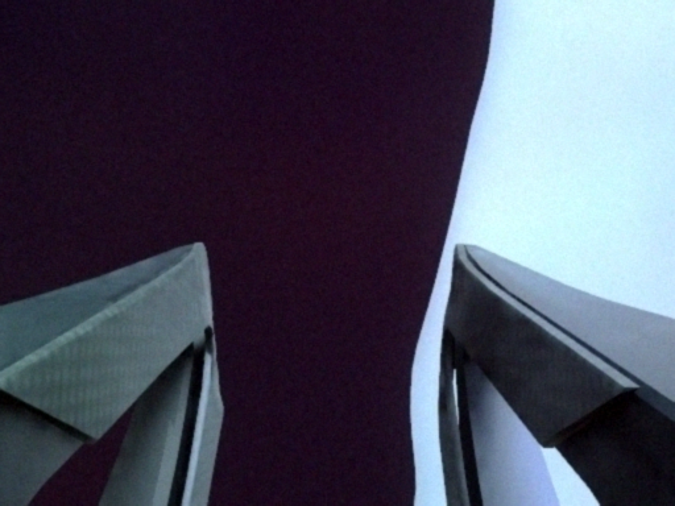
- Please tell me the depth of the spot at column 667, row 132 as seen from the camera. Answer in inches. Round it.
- Estimated at 9in.
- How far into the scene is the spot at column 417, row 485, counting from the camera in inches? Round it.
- I'd estimate 8in.
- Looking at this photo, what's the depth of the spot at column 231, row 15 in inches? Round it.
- The camera is 8in from the spot at column 231, row 15.
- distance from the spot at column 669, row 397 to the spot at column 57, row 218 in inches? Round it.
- I'd say 7in.
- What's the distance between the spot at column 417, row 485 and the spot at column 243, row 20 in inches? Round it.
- About 5in apart.
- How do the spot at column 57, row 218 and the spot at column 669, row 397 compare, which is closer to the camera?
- The spot at column 669, row 397, I think.
